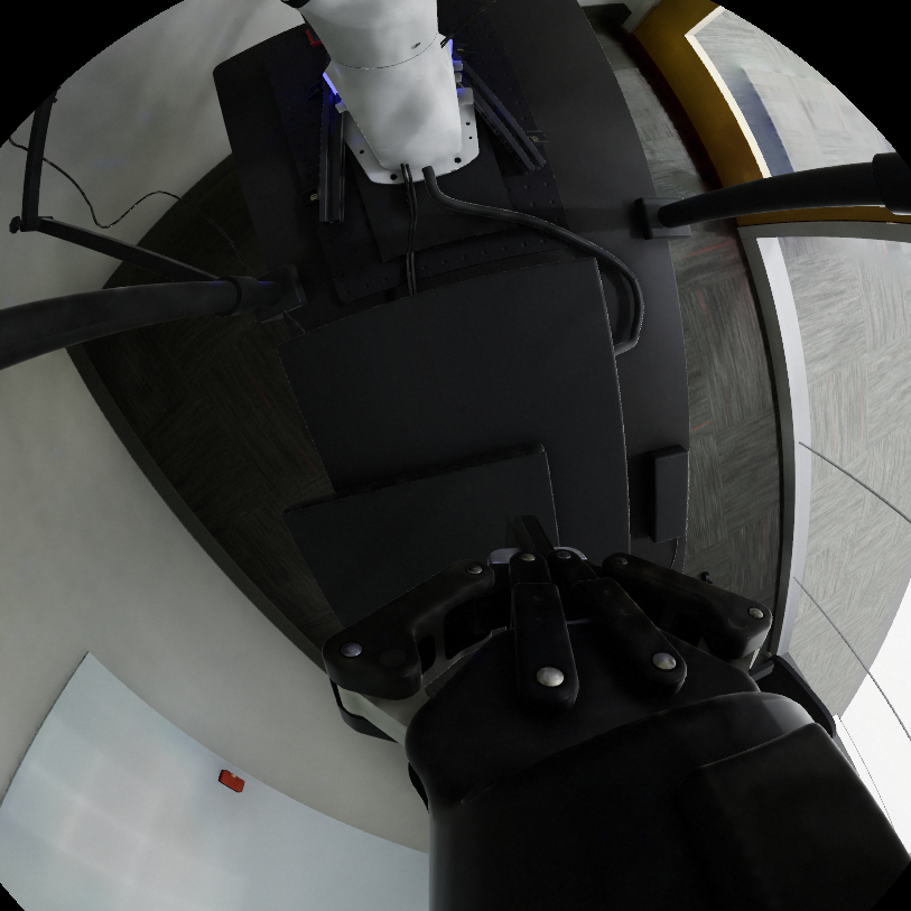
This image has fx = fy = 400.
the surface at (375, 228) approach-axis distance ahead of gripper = 0.34 m
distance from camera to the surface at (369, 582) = 0.54 m
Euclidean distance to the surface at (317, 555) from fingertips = 0.40 m
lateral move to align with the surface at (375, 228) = Left: 0.11 m
